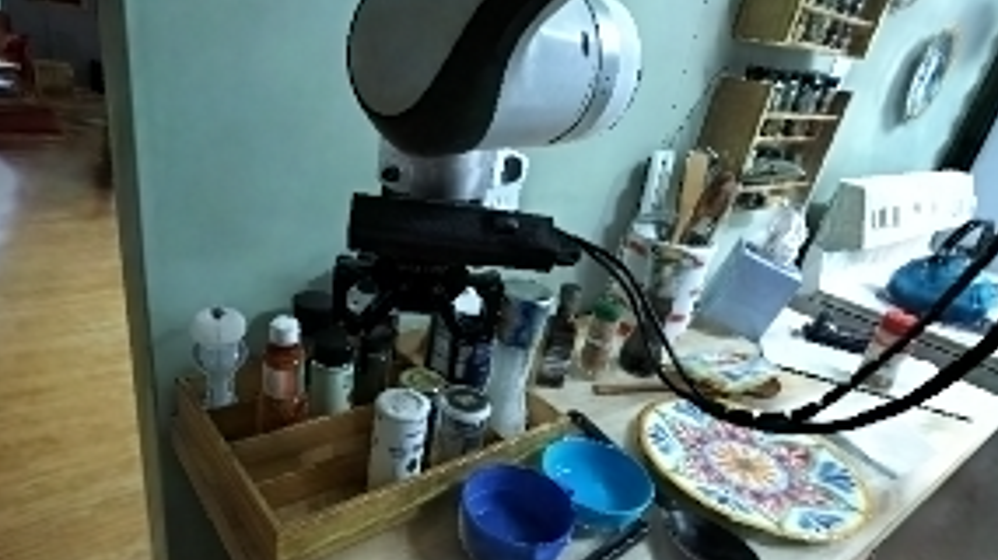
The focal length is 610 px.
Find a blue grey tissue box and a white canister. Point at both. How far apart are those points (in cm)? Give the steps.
Blue grey tissue box: pixel (751, 295), depth ≈ 106.4 cm
White canister: pixel (397, 442), depth ≈ 56.0 cm
Gap across the image ≈ 61.0 cm
Depth gap = 106.4 - 56.0 = 50.4 cm
Distance = √(gap across the image² + depth gap²) = √(61.0² + 50.4²) = 79.1 cm
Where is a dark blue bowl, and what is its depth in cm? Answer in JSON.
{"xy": [527, 533], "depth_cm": 60.3}
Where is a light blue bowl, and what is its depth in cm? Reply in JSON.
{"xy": [590, 463], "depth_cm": 69.5}
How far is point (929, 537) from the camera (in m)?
1.315
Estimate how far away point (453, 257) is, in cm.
40.4
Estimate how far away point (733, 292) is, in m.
1.074
